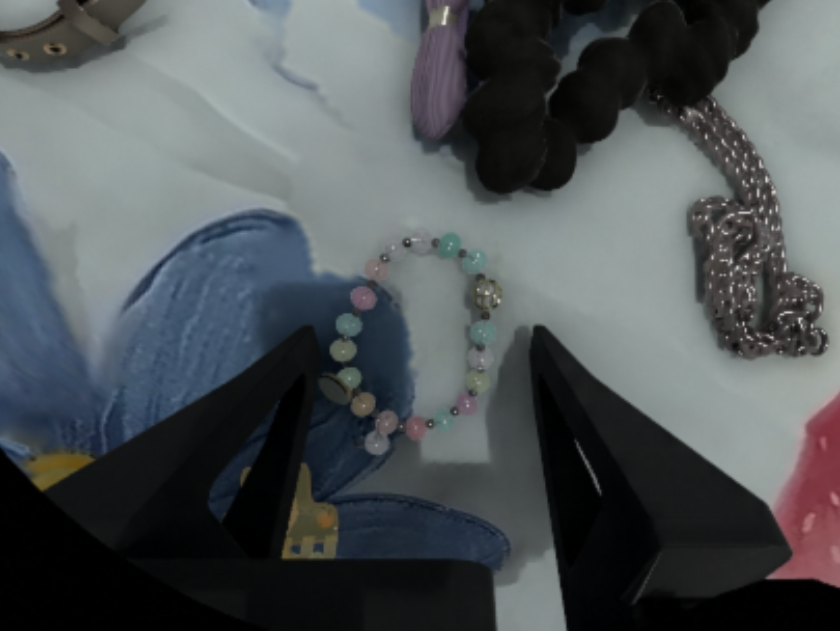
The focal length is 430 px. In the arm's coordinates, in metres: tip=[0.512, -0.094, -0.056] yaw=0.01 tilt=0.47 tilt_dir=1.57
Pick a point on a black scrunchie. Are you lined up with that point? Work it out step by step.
Black scrunchie: at (532, 9)
Spot straight below the gripper: (426, 329)
Gap right in the picture ≈ 0.028 m
Gap up in the picture ≈ 0.086 m
Picture right, in the arm's axes = (cos(yaw), sin(yaw)) = (cos(0.01), sin(0.01)) = (1.000, 0.010)
Picture up, in the arm's axes = (-sin(yaw), cos(yaw)) = (-0.010, 1.000)
Move = gap right × picture right + gap up × picture up = 0.028 × (1.000, 0.010) + 0.086 × (-0.010, 1.000) = (0.027, 0.086) m
New position = tip + move = (0.512, -0.094) + (0.027, 0.086) = (0.539, -0.008) m
Distance to move = √(0.027² + 0.086²) = 0.090 m
Lined up (within 0.02 m)? 0.090 ≥ 0.02, so no
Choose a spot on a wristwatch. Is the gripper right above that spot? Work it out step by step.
Wristwatch: at (75, 28)
Spot straight below the gripper: (426, 329)
Gap right in the picture ≈ -0.092 m
Gap up in the picture ≈ 0.088 m
Picture right, in the arm's axes = (cos(yaw), sin(yaw)) = (cos(0.01), sin(0.01)) = (1.000, 0.010)
Picture up, in the arm's axes = (-sin(yaw), cos(yaw)) = (-0.010, 1.000)
Move = gap right × picture right + gap up × picture up = -0.092 × (1.000, 0.010) + 0.088 × (-0.010, 1.000) = (-0.093, 0.087) m
New position = tip + move = (0.512, -0.094) + (-0.093, 0.087) = (0.419, -0.007) m
Distance to move = √((-0.093)² + 0.087²) = 0.127 m
Lined up (within 0.02 m)? 0.127 ≥ 0.02, so no
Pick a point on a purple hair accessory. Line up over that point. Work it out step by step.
Purple hair accessory: at (446, 17)
Spot straight below the gripper: (426, 329)
Gap right in the picture ≈ 0.008 m
Gap up in the picture ≈ 0.090 m
Picture right, in the arm's axes = (cos(yaw), sin(yaw)) = (cos(0.01), sin(0.01)) = (1.000, 0.010)
Picture up, in the arm's axes = (-sin(yaw), cos(yaw)) = (-0.010, 1.000)
Move = gap right × picture right + gap up × picture up = 0.008 × (1.000, 0.010) + 0.090 × (-0.010, 1.000) = (0.007, 0.090) m
New position = tip + move = (0.512, -0.094) + (0.007, 0.090) = (0.519, -0.004) m
Distance to move = √(0.007² + 0.090²) = 0.090 m
Already lined up (within 0.02 m)? 0.090 ≥ 0.02, so no
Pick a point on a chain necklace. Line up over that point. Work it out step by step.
Chain necklace: at (733, 297)
Spot straight below the gripper: (426, 329)
Gap right in the picture ≈ 0.100 m
Gap up in the picture ≈ 0.012 m
Picture right, in the arm's axes = (cos(yaw), sin(yaw)) = (cos(0.01), sin(0.01)) = (1.000, 0.010)
Picture up, in the arm's axes = (-sin(yaw), cos(yaw)) = (-0.010, 1.000)
Move = gap right × picture right + gap up × picture up = 0.100 × (1.000, 0.010) + 0.012 × (-0.010, 1.000) = (0.100, 0.013) m
New position = tip + move = (0.512, -0.094) + (0.100, 0.013) = (0.612, -0.081) m
Distance to move = √(0.100² + 0.013²) = 0.101 m
Already lined up (within 0.02 m)? 0.101 ≥ 0.02, so no
